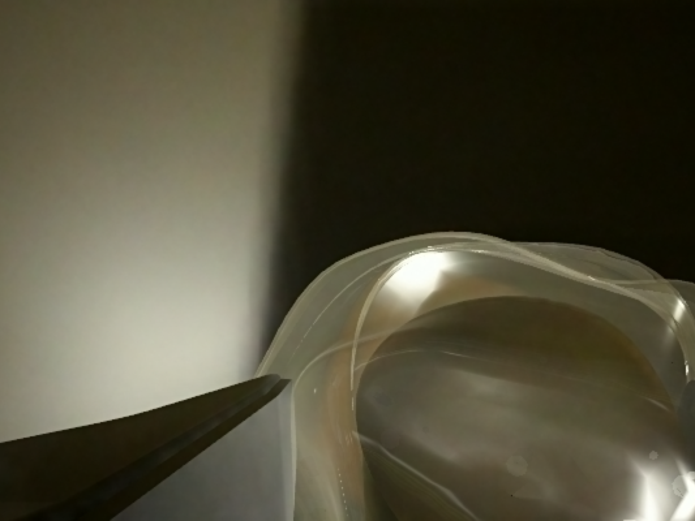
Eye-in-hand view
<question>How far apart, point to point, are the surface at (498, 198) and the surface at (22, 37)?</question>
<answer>~5.7 cm.</answer>
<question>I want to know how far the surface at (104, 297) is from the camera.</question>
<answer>~10.5 cm.</answer>
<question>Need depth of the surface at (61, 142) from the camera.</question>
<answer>~10.3 cm.</answer>
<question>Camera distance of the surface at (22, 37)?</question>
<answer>~10.3 cm.</answer>
